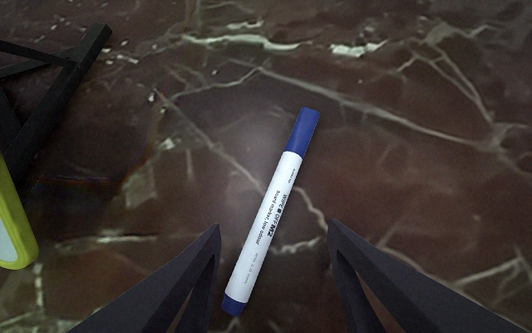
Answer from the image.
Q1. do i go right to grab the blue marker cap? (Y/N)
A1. Y.

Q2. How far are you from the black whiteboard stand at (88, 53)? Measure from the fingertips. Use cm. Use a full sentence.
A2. The straight-line distance between the gripper tips and the black whiteboard stand is 23.1 centimeters.

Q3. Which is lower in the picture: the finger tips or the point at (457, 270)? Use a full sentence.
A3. The point at (457, 270) is lower in the picture.

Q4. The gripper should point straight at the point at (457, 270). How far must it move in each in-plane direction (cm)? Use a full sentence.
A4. The planar move that aligns the end effector with the point at (457, 270) is 12.5 centimeters right and 4.7 centimeters down.

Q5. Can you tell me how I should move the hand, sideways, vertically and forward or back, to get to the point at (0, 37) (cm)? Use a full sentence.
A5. Using the gripper's own axes, the move from the fingertips to the point at (0, 37) is 27.0 centimeters left, 9.9 centimeters up and 16.6 centimeters forward.

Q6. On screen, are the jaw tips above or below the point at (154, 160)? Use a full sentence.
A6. In the shot, the jaw tips are below the point at (154, 160).

